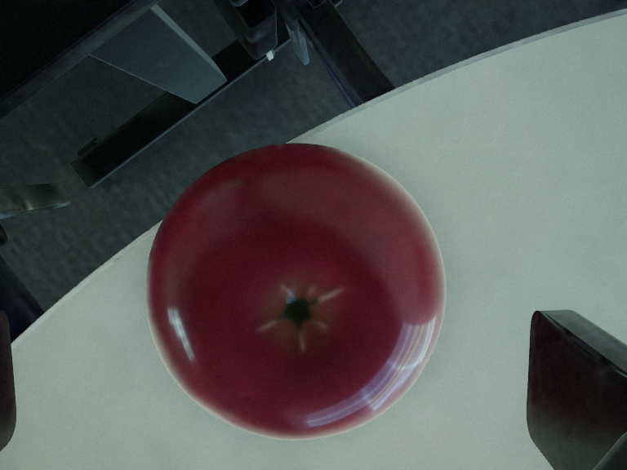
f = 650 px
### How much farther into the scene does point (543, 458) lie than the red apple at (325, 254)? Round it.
approximately 8cm

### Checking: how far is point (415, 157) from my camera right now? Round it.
approximately 21cm

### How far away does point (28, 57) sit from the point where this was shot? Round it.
approximately 27cm

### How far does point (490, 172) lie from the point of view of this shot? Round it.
approximately 21cm

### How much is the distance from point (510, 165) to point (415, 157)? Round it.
approximately 3cm

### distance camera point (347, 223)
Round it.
approximately 14cm

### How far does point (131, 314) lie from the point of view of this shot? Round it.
approximately 21cm

